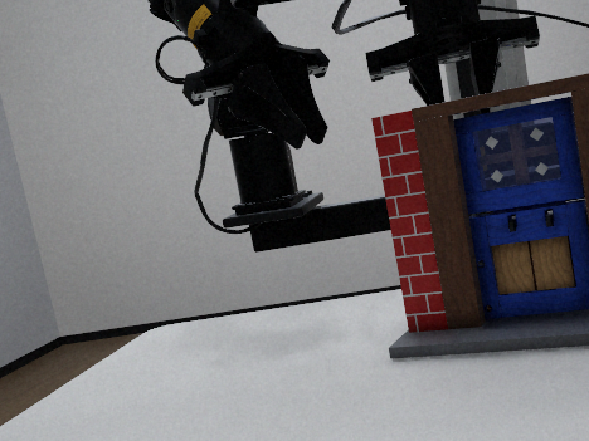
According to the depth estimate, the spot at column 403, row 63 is 67.9 cm from the camera.
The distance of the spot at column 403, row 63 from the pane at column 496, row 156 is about 13.3 cm.
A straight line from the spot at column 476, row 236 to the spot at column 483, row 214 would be 2.2 cm long.
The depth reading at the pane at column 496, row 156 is 59.7 cm.
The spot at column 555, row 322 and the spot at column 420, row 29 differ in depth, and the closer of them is the spot at column 555, row 322.
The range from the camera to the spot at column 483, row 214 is 62.0 cm.
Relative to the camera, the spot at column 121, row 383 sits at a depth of 69.3 cm.
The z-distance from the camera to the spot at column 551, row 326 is 56.5 cm.
